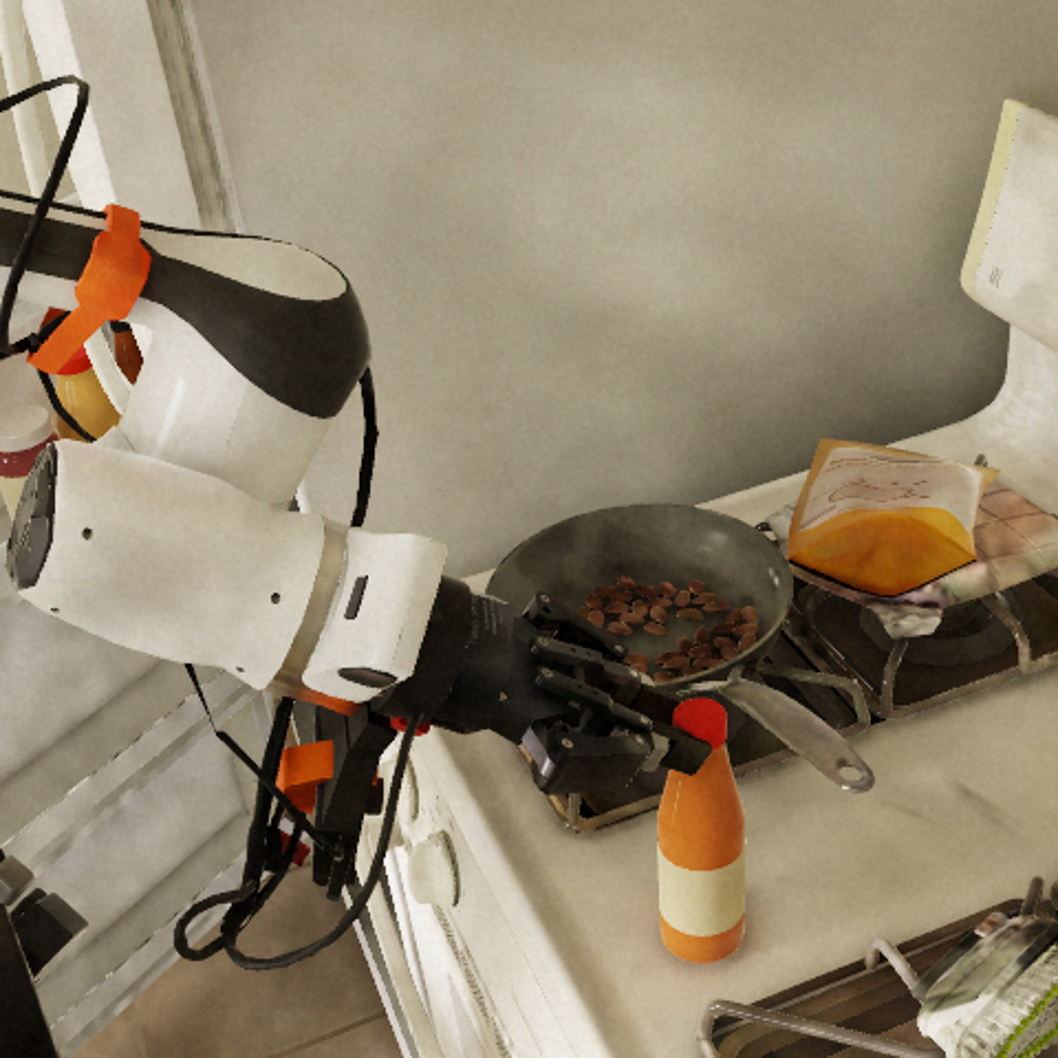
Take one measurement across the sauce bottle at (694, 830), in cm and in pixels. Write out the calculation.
True span: about 4.7 cm
Endpoints: (657, 830), (745, 830)
Apparent span = 745 - 657 = 88 px
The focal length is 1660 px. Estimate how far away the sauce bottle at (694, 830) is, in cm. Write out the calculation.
Distance from the camera = focal length * true span / apparent span = 1660 * 4.7 / 88 = 88.7 cm
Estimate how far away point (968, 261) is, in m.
1.30
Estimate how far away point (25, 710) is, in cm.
179.6
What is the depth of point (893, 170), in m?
1.27
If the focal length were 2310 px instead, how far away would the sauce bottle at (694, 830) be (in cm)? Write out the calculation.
Distance from the camera = focal length * true span / apparent span = 2310 * 4.7 / 88 = 123.4 cm
